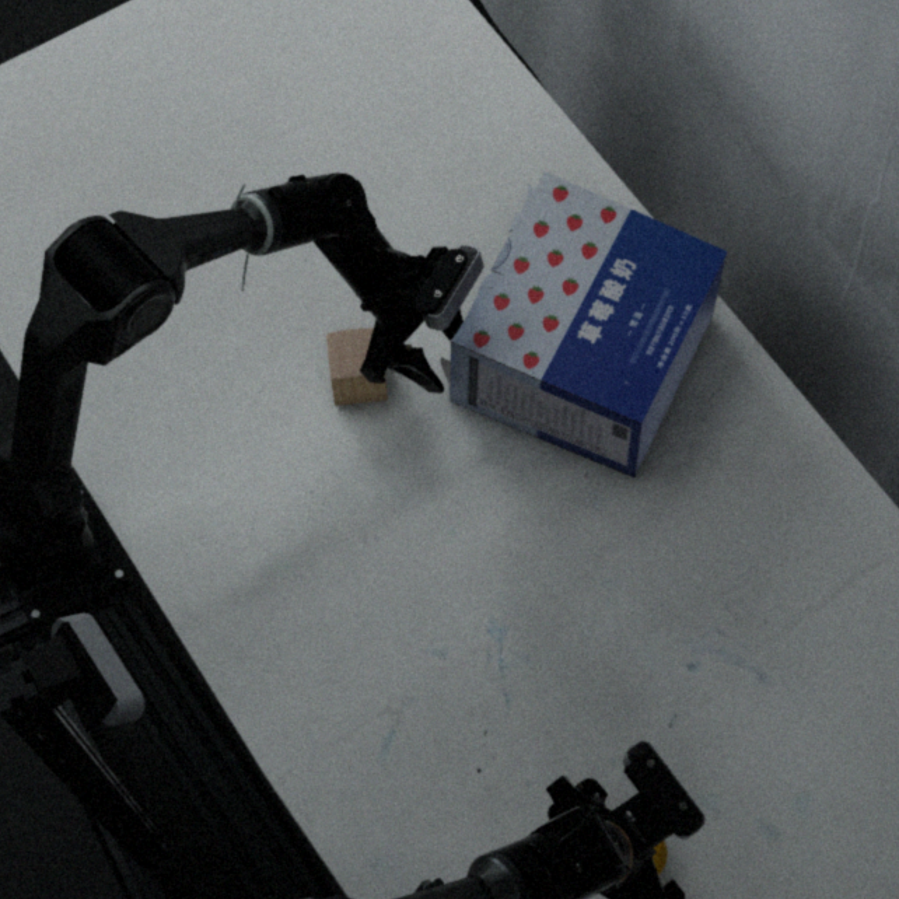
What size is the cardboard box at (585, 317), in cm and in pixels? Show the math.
True size ≈ 25.8 cm
Opposite edges: (533, 435), (633, 210)
Apparent size = √((633 - 533)² + (435 - 210)²) = 246 px
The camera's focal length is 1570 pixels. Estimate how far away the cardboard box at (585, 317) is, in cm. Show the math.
Depth = focal length × true size / apparent size = 1570 × 25.8 / 246 = 164.7 cm
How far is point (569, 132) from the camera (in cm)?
185.4
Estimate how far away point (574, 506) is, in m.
1.687
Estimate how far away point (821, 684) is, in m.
1.621
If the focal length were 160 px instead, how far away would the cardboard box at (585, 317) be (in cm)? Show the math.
Depth = focal length × true size / apparent size = 160 × 25.8 / 246 = 16.8 cm
